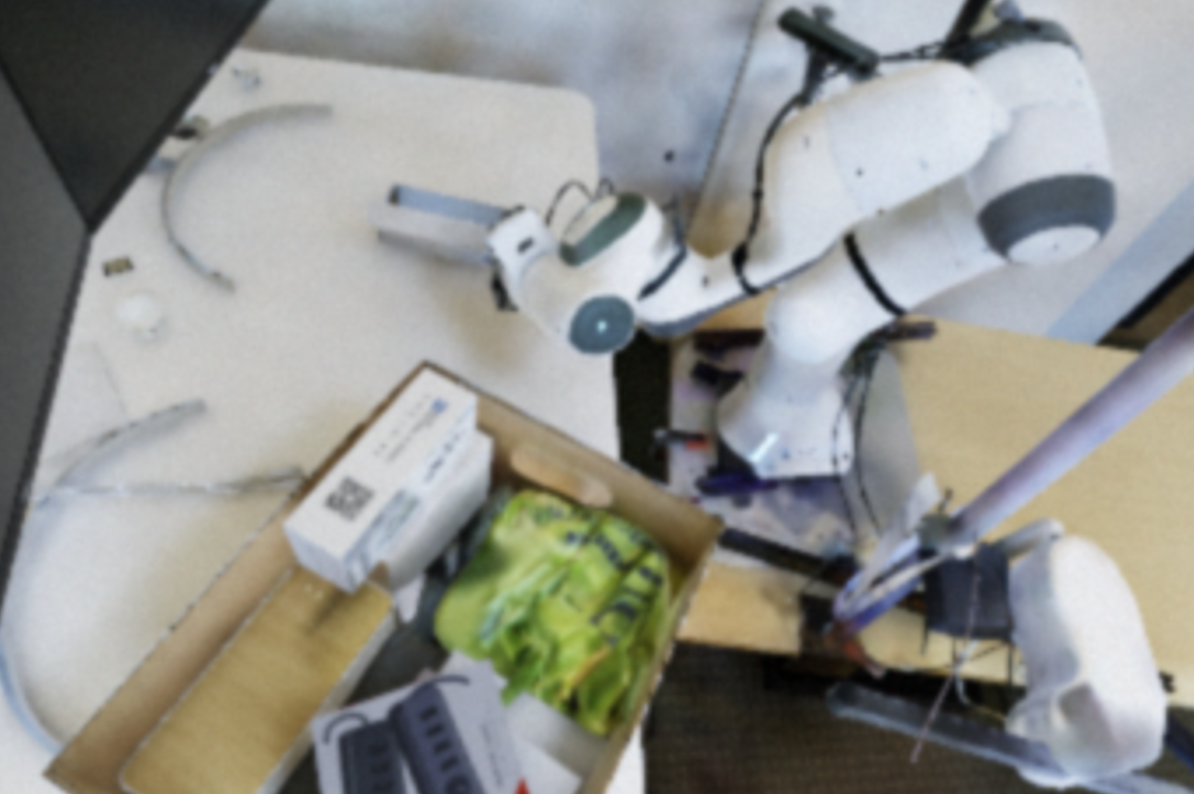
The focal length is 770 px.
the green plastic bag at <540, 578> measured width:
19 cm
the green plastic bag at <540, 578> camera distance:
70 cm
